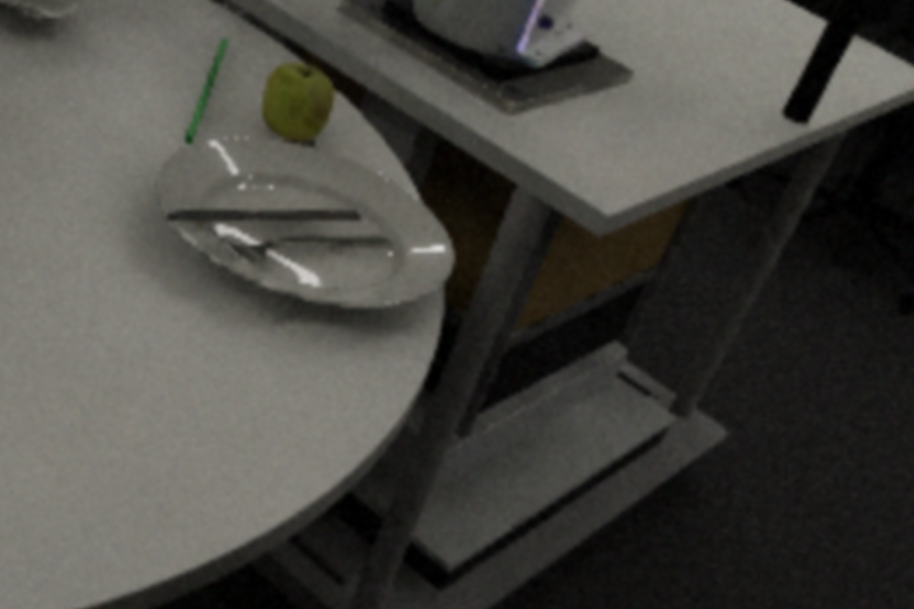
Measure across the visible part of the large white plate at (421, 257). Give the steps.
Physical size ≈ 25.4 cm
Edges: (158, 174), (451, 271)
Size in the image = √((451 - 158)² + (271 - 174)²) = 309 px
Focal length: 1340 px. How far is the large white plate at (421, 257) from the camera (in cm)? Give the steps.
Distance from the camera = focal length · physical size / size in the image = 1340 · 25.4 / 309 = 110.1 cm
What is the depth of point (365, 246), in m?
1.133
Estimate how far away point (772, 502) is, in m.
2.389
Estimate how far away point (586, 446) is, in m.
2.076
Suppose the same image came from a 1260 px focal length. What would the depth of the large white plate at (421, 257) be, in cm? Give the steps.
Distance from the camera = focal length · physical size / size in the image = 1260 · 25.4 / 309 = 103.6 cm
